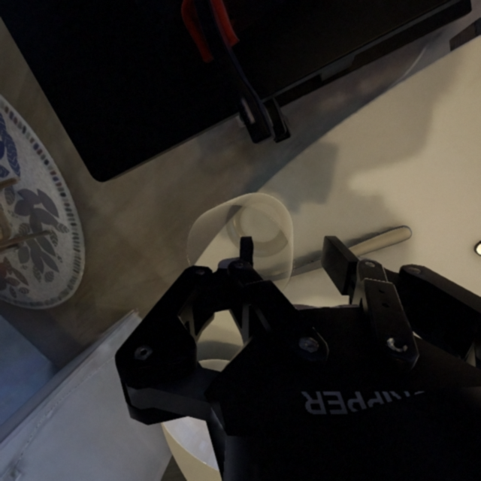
finger alignment to the spot at [128, 46]: left: 13 centimeters, up: 14 centimeters
the spot at [65, 33] side relative to gripper (left/right): left
lateral correction for the spot at [138, 157]: left
the spot at [128, 46] along-axis offset from the jaw tips: 11 centimeters
depth to the spot at [138, 157]: 25 centimeters
Up/down (gripper camera) from the gripper axis to the spot at [65, 33]: up
